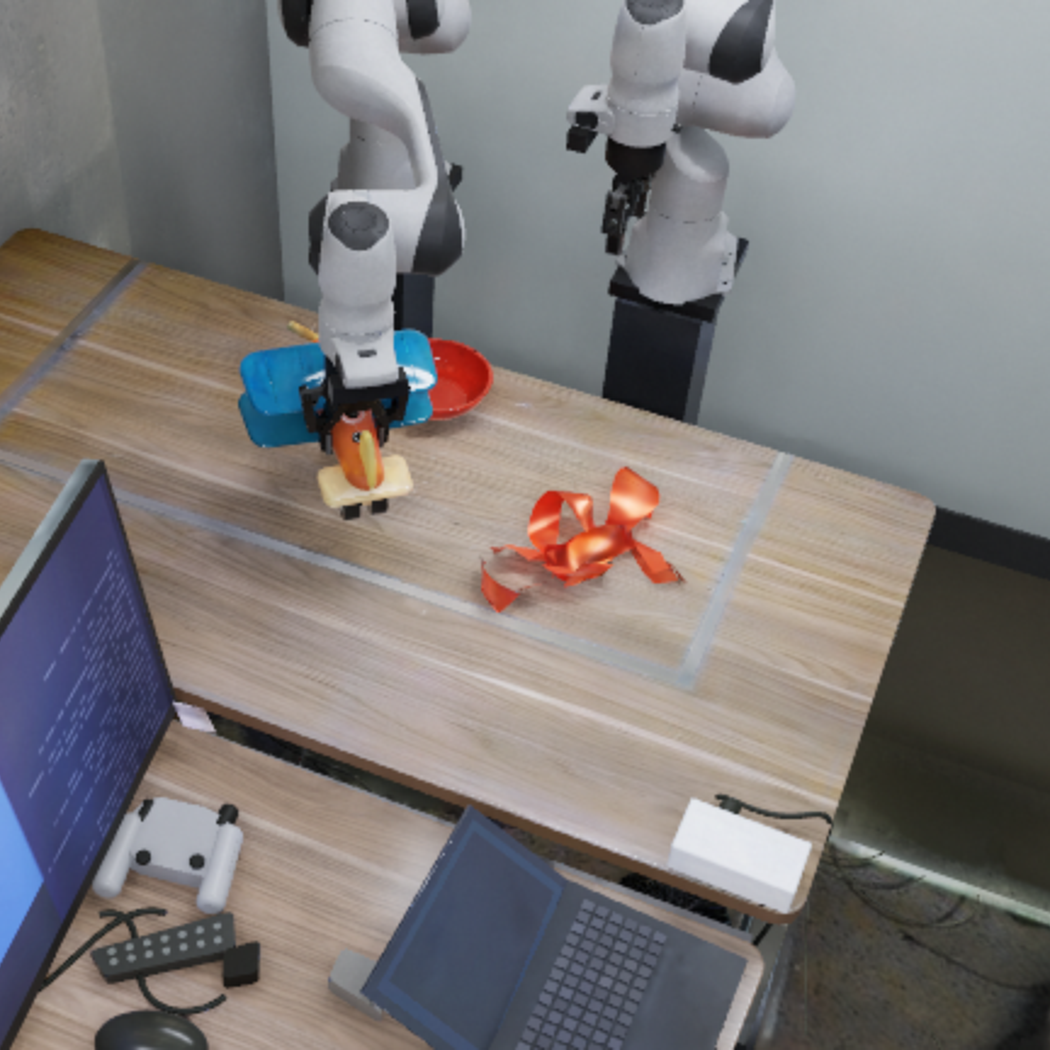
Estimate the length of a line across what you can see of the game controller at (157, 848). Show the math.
Real size ≈ 14.0 cm
Opposite edges: (112, 842), (235, 860)
Size in pixels = √((235 − 112)² + (860 − 842)²) = 124 px
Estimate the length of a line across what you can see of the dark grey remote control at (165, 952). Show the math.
Real size ≈ 14.7 cm
Opposite edges: (100, 970), (235, 933)
Size in pixels = √((235 − 100)² + (970 − 933)²) = 140 px
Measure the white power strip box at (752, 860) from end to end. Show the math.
Real size ≈ 13.6 cm
Opposite edges: (678, 832), (799, 878)
Size in pixels = √((799 − 678)² + (878 − 832)²) = 129 px
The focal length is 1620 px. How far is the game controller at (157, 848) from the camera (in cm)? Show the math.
Distance from the camera = focal length × real size ÷ size in pixels = 1620 × 14.0 ÷ 124 = 182.9 cm
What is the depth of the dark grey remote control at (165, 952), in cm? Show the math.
Distance from the camera = focal length × real size ÷ size in pixels = 1620 × 14.7 ÷ 140 = 170.1 cm
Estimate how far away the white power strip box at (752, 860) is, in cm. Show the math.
Distance from the camera = focal length × real size ÷ size in pixels = 1620 × 13.6 ÷ 129 = 170.8 cm
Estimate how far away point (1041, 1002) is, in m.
2.660
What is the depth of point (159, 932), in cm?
174.9
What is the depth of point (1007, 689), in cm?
313.2
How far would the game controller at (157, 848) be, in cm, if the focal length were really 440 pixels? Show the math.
Distance from the camera = focal length × real size ÷ size in pixels = 440 × 14.0 ÷ 124 = 49.7 cm
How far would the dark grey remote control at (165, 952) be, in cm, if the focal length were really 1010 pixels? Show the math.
Distance from the camera = focal length × real size ÷ size in pixels = 1010 × 14.7 ÷ 140 = 106.0 cm
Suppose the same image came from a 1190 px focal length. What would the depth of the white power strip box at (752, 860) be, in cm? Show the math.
Distance from the camera = focal length × real size ÷ size in pixels = 1190 × 13.6 ÷ 129 = 125.5 cm
